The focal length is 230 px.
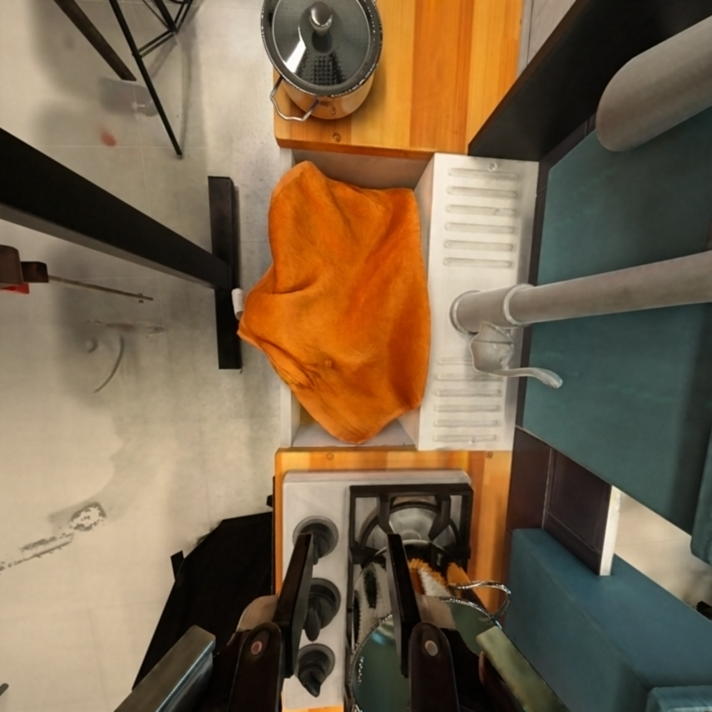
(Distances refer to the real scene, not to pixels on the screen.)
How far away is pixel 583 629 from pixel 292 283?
36.1 centimetres

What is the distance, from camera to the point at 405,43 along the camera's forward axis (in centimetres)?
22.3

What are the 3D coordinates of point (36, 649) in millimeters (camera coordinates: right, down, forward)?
(-1201, 1107, 850)

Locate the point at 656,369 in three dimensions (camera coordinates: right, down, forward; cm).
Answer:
(16.4, 0.7, 12.4)

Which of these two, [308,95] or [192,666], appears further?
[308,95]

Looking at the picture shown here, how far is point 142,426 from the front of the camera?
79.9 cm

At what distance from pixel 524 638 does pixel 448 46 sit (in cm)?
57.7

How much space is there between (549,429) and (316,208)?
1.018 feet

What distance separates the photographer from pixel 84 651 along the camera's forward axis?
2.835 ft

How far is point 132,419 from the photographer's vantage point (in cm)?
79.4

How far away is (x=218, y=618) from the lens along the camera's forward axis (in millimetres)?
584

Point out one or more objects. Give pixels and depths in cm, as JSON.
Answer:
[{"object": "orange towel", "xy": [351, 356], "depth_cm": 26.5}, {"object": "black furniture stand", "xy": [24, 192], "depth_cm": 25.8}, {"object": "stove knob", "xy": [310, 662], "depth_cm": 25.4}, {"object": "steel pan", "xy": [306, 100], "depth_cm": 20.6}, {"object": "tap lever", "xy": [545, 374], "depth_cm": 15.7}]

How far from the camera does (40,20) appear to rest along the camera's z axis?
2.180 feet

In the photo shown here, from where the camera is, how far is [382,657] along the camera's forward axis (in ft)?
0.729

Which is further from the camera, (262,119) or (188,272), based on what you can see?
(262,119)

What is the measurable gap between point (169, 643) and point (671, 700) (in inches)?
35.29

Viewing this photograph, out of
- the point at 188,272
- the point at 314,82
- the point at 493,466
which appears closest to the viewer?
the point at 314,82

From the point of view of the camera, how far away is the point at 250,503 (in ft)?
2.805
